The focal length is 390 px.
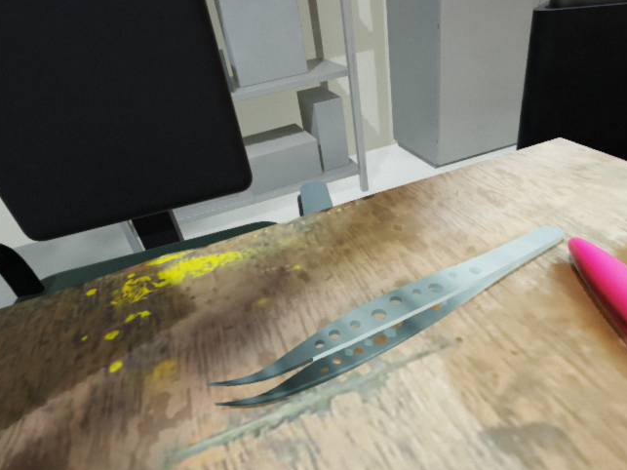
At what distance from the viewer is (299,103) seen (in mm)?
1845

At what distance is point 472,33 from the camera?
152.7 cm

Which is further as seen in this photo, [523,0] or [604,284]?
[523,0]

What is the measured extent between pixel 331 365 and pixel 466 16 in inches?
68.21

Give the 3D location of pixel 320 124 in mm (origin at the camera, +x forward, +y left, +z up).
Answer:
(1651, -29, 465)

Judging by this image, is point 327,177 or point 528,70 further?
point 327,177

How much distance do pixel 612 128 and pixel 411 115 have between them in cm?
169.0

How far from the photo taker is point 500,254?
0.13 metres

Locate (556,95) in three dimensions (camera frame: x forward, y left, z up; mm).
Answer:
(299, -187, 108)

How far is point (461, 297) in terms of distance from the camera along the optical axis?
0.12m

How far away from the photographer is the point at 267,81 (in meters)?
1.53

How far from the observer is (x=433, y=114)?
5.580 feet

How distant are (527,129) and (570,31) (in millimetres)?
76

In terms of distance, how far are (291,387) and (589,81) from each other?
0.31 m

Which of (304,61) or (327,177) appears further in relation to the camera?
(327,177)

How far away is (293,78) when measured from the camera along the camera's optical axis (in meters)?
1.51

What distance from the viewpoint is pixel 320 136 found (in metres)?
1.68
